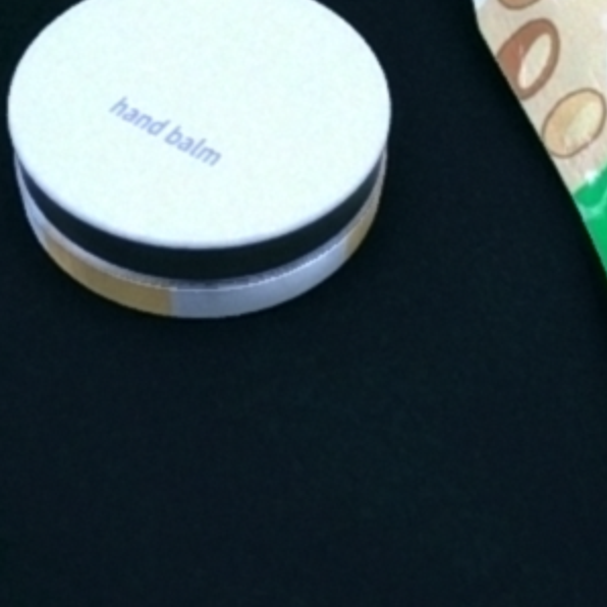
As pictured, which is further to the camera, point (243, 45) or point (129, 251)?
point (243, 45)

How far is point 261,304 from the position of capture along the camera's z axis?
179 mm

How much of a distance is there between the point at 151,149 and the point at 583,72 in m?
0.10

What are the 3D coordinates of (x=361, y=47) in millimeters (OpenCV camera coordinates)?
(12, -53, 189)

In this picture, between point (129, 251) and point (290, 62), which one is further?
point (290, 62)

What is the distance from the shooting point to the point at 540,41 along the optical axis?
207 millimetres

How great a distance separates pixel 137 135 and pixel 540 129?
0.298 feet

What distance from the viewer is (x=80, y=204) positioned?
0.16 meters

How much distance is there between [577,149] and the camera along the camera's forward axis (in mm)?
198

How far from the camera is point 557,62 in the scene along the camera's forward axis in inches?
7.99

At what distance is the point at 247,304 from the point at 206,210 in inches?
0.88

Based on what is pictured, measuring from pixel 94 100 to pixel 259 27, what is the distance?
0.04 m

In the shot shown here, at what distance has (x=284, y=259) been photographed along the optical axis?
6.72 inches

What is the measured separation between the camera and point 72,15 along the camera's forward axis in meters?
0.19

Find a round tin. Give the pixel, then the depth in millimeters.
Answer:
(180, 300), 173 millimeters

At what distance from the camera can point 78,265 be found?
0.576ft

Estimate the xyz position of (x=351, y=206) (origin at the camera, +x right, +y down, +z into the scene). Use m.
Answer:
(0.009, -0.018, 0.174)
